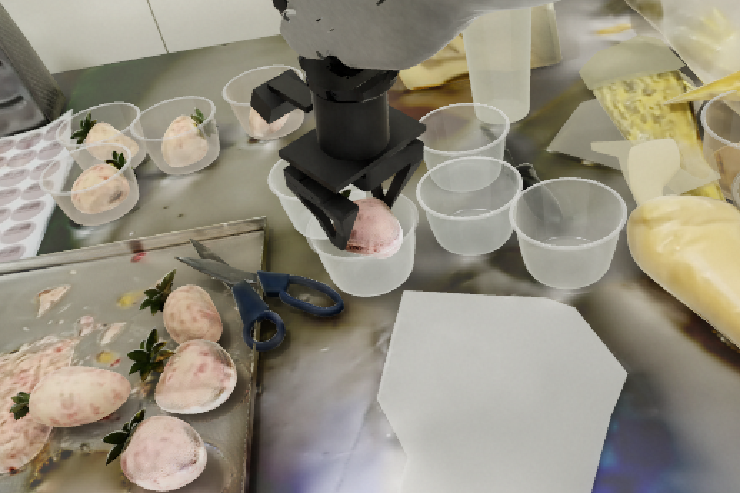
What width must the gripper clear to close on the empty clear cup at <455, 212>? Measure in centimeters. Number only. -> 9.4
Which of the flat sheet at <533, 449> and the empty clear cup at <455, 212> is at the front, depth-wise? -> flat sheet
